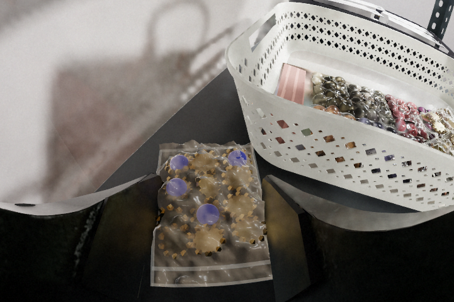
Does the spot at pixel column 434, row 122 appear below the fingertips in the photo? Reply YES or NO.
NO.

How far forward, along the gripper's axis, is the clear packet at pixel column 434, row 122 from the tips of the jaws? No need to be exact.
Along the tool axis, the clear packet at pixel column 434, row 122 sits beyond the tool tip by 4 cm.

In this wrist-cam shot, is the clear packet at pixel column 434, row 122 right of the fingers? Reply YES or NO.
YES

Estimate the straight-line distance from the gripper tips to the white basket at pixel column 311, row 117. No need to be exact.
From the end effector fingertips to the white basket at pixel column 311, row 117 it is 6 cm.

